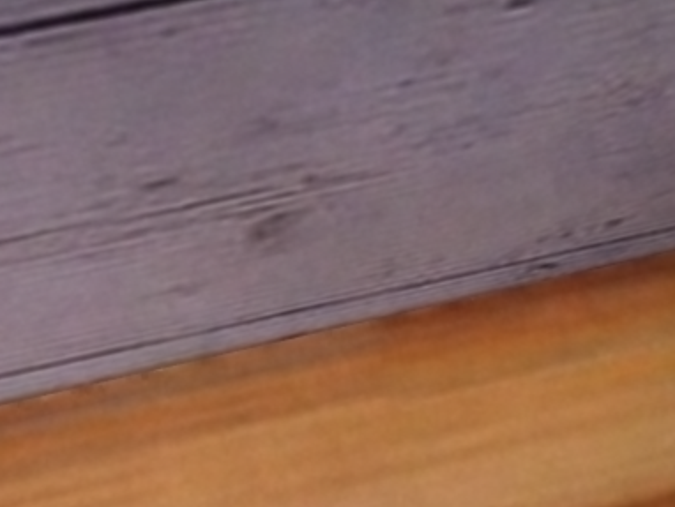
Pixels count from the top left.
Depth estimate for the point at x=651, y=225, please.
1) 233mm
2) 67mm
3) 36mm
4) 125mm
1)
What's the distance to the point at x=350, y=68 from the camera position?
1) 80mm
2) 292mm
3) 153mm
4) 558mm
3)
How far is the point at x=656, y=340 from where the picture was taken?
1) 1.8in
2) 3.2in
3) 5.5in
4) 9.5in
4)
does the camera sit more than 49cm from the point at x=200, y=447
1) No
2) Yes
1)
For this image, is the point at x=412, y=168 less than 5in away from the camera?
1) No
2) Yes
1)
